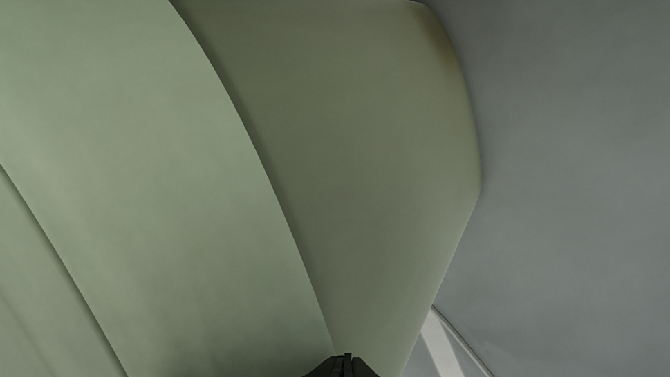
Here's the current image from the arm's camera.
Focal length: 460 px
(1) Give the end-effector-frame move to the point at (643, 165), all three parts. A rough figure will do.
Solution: right by 26 cm / up by 3 cm / forward by 27 cm
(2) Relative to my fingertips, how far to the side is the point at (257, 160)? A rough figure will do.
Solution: left by 3 cm
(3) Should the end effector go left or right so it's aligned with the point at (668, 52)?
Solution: right
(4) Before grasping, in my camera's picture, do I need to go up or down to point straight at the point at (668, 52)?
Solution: up
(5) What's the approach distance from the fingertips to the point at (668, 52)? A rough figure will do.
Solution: roughly 25 cm
